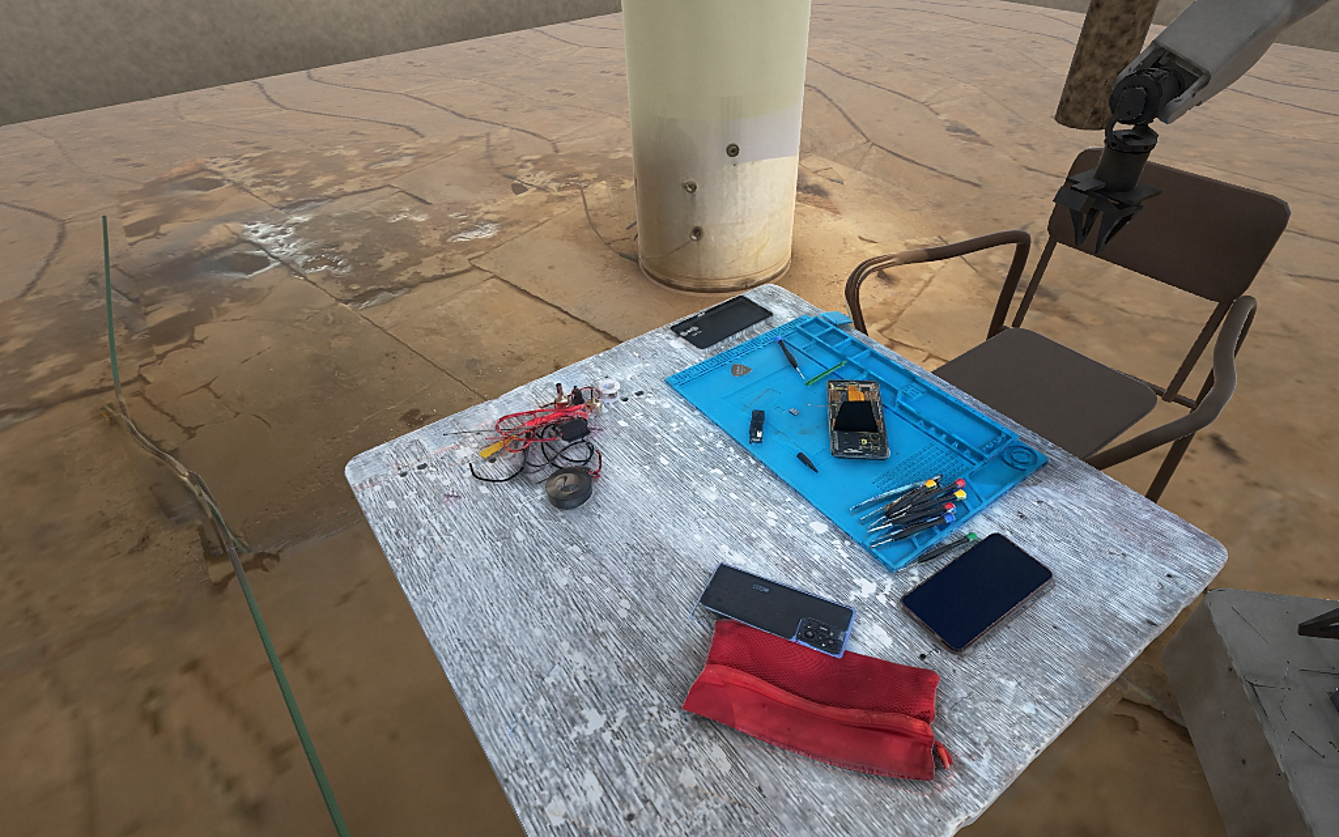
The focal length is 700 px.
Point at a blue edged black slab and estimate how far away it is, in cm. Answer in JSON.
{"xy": [790, 611], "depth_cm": 76.9}
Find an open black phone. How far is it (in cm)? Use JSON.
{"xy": [846, 390], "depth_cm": 104.5}
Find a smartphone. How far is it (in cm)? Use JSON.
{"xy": [1002, 581], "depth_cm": 78.3}
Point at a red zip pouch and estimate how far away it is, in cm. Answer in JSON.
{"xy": [739, 692], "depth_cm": 68.3}
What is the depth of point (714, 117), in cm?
218.3
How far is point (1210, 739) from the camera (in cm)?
120.2
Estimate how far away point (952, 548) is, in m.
0.83
